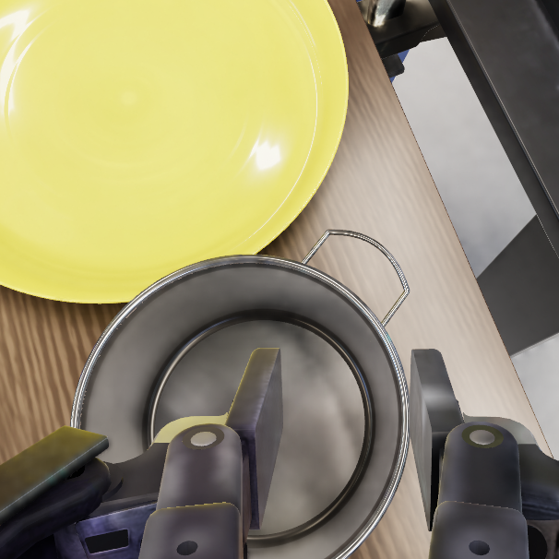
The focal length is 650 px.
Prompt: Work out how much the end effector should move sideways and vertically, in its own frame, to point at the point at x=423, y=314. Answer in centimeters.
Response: It's 3.0 centimeters to the right and 2.5 centimeters down.

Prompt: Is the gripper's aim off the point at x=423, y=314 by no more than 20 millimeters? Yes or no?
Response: no

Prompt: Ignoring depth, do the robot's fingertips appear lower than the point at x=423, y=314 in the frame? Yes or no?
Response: Yes.

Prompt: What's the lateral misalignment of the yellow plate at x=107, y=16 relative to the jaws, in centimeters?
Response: 10.6 centimeters to the left or so.

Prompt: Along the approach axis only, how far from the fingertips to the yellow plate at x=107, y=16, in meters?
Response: Approximately 0.167 meters.

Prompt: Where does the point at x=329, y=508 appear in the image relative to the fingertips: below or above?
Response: In the image, the point at x=329, y=508 is below the fingertips.

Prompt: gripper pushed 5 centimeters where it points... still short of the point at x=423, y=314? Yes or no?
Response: yes

